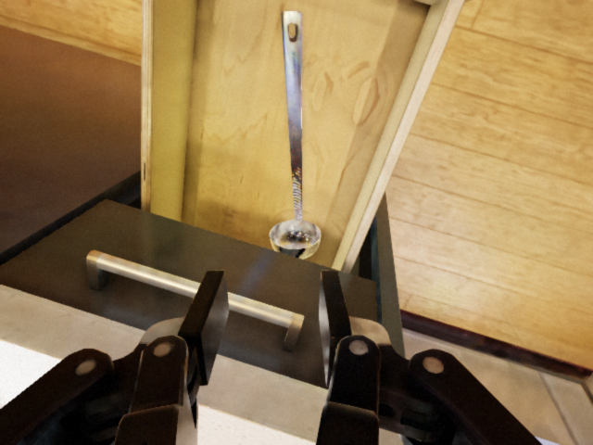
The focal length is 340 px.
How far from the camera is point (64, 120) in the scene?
51.3cm

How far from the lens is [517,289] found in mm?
1164

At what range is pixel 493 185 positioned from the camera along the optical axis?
3.312 feet

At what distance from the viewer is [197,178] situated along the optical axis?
0.479 metres

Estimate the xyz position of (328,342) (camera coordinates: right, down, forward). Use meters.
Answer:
(0.010, 0.037, 0.104)

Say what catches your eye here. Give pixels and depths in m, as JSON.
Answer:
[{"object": "long steel ladle", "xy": [282, 235], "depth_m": 0.484}]

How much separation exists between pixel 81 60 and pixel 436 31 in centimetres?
86.5

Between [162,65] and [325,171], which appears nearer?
[162,65]

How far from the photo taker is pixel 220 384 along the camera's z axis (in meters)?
0.211

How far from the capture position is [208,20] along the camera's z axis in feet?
1.246

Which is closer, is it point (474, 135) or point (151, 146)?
point (151, 146)

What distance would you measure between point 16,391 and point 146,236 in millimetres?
154

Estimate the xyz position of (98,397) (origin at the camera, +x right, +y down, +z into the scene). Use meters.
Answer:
(-0.049, 0.044, 0.085)

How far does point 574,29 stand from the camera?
0.801 m

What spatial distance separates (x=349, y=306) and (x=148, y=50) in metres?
0.309

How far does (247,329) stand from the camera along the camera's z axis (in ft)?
0.899

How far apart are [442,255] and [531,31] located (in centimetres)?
66.4

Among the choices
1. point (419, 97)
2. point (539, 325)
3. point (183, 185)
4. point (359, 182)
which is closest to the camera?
point (419, 97)
